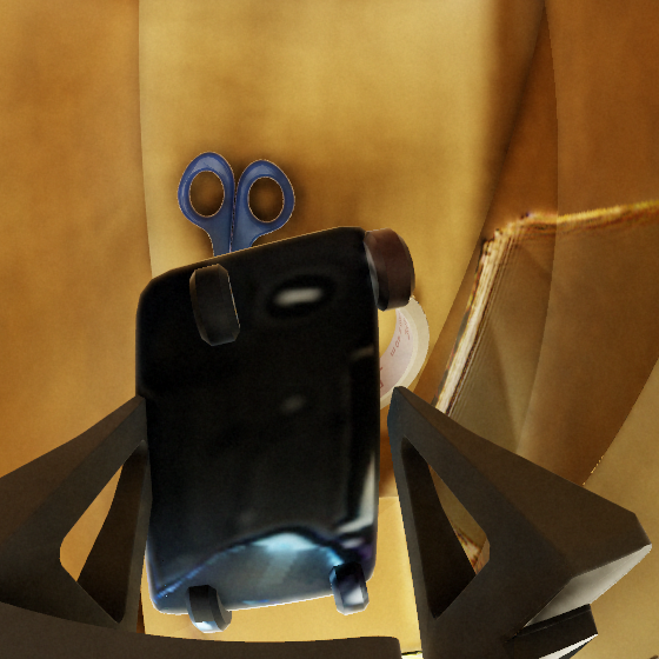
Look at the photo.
Give the lateral move that would center the gripper on the small blue scissors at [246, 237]. Answer in centimeters.
Estimate: 1.2 centimetres left.
Camera distance of the small blue scissors, in centimeters?
Roughly 18.6 centimetres.
